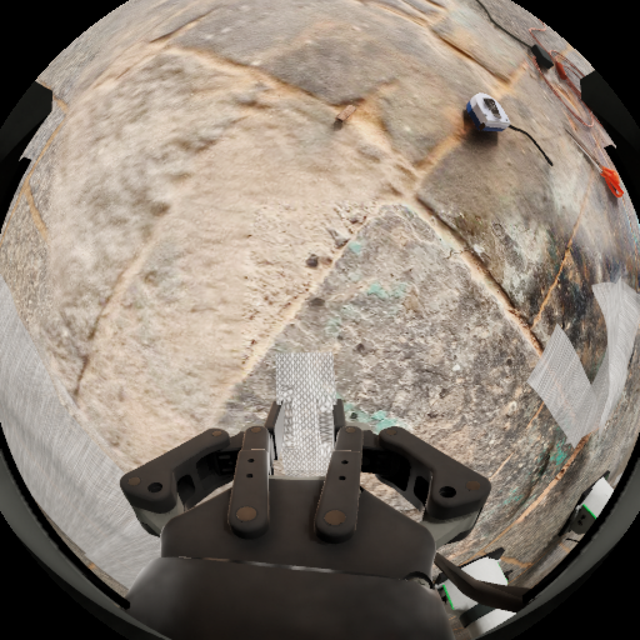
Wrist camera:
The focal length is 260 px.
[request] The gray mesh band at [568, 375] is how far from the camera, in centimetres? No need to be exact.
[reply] About 26 centimetres
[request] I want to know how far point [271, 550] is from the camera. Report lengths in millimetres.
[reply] About 49 millimetres
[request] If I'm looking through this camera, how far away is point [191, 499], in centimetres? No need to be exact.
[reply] About 8 centimetres
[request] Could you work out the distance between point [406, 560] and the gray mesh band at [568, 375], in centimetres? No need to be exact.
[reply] About 43 centimetres
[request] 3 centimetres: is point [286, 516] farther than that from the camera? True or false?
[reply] True
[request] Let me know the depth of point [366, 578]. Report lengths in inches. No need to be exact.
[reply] About 1 inch
